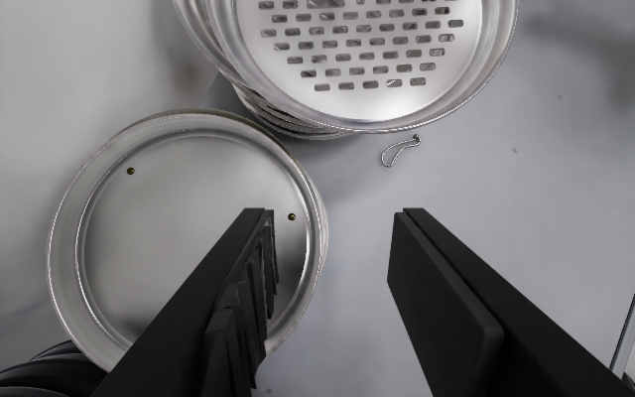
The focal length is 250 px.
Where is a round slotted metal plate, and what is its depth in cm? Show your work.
Position in the image: (382, 107)
Opposite edges: (234, 67), (499, 67)
Span in pixels = 499 - 234 = 265 px
True span ~ 12.8 cm
Depth = focal length * true span / span in pixels = 250 * 12.8 / 265 = 12.1 cm
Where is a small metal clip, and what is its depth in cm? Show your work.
Position in the image: (417, 136)
Opposite edges: (382, 162), (417, 134)
Span in pixels = sqrt((417 - 382)**2 + (162 - 134)**2) = 45 px
True span ~ 4.0 cm
Depth = focal length * true span / span in pixels = 250 * 4.0 / 45 = 22.2 cm
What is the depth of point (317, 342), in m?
0.206
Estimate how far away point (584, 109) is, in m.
0.224
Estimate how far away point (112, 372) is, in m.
0.030
